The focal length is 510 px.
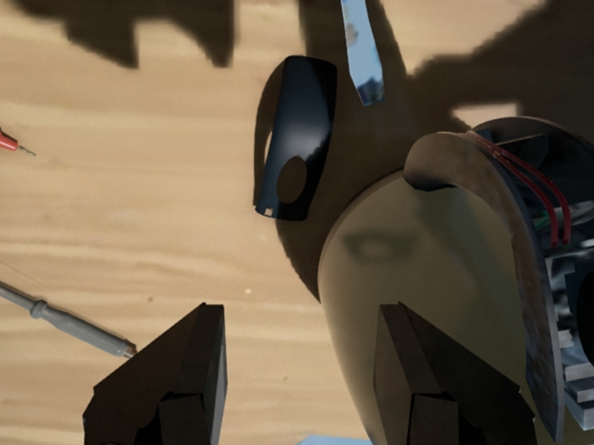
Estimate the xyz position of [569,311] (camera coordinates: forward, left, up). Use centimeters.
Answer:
(14.5, -7.7, -2.5)

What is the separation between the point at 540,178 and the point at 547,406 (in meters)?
0.067

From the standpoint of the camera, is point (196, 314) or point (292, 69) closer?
point (196, 314)

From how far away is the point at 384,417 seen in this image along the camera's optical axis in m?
0.127

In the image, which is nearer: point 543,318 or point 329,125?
point 543,318

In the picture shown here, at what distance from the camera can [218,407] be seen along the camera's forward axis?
123mm

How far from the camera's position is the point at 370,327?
0.226 metres

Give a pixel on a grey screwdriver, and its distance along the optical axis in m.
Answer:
[82, 332], 0.343 m

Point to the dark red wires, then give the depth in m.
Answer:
(536,190), 0.142 m

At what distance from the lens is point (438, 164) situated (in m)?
0.213

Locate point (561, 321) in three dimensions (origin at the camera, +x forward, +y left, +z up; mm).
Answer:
(146, -75, -28)

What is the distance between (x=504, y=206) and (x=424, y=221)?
94 mm

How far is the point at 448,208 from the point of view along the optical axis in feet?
0.805

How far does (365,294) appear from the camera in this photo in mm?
239

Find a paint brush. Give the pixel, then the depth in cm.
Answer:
[367, 72], 28.9 cm

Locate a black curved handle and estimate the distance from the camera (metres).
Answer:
[296,134], 0.278 metres

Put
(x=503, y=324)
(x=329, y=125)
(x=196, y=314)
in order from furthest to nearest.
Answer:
(x=329, y=125)
(x=503, y=324)
(x=196, y=314)

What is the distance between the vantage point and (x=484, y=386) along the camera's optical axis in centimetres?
10.4

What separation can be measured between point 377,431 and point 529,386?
73mm

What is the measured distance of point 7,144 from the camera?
0.969 ft

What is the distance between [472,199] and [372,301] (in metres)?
0.071
